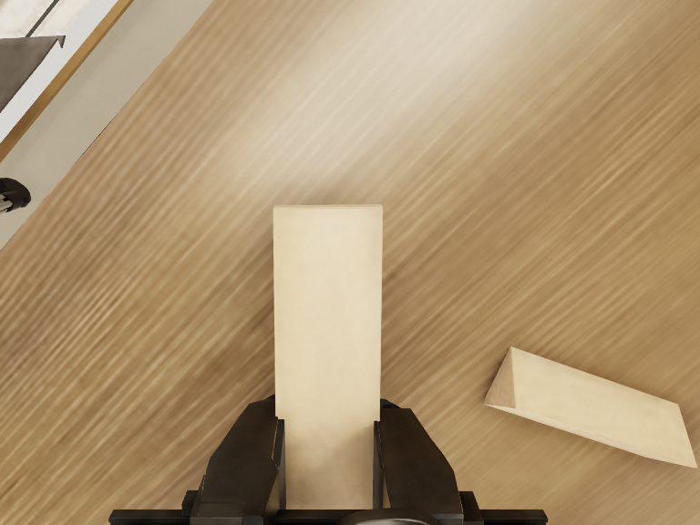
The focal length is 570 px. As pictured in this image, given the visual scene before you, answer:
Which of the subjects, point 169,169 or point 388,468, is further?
point 169,169

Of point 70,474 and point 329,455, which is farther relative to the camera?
point 70,474

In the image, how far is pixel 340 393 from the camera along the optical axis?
15.4 centimetres

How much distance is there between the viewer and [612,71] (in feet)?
0.646

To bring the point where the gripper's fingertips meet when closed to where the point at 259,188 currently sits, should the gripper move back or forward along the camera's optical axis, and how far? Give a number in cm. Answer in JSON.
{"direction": "forward", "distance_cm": 2.8}

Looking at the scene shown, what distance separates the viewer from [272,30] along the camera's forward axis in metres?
0.185

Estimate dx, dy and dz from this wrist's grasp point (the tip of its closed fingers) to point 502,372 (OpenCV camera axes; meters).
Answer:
(0.066, -0.009, 0.051)

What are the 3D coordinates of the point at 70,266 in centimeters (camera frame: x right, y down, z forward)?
(-10.1, 0.1, 20.2)

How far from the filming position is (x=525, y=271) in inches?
8.47

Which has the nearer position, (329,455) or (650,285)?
(329,455)

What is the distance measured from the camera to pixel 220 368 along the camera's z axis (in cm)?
21.7

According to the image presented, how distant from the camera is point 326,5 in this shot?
0.184 meters

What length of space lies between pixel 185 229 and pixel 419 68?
0.098 meters

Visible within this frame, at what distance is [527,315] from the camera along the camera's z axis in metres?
0.220

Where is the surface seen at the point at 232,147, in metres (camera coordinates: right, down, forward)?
(-0.041, -0.040, 0.194)

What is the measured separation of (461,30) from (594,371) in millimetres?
140

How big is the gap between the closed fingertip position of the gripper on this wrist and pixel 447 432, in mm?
79

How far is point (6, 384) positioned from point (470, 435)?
7.22 inches

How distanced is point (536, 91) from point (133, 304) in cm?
16.2

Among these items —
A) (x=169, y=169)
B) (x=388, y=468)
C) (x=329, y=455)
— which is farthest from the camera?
(x=169, y=169)

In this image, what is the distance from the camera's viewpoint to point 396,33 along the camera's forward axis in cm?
18.8

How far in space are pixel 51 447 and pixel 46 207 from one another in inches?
3.83

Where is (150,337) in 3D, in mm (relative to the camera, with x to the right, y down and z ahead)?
(-75, 28, 212)

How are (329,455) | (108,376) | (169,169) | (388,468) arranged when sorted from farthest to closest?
(108,376)
(169,169)
(329,455)
(388,468)

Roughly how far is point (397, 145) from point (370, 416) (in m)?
0.094

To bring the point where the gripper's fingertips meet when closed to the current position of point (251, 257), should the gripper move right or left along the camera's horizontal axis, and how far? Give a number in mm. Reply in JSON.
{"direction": "left", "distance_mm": 29}

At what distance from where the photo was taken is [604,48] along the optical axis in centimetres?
19.5
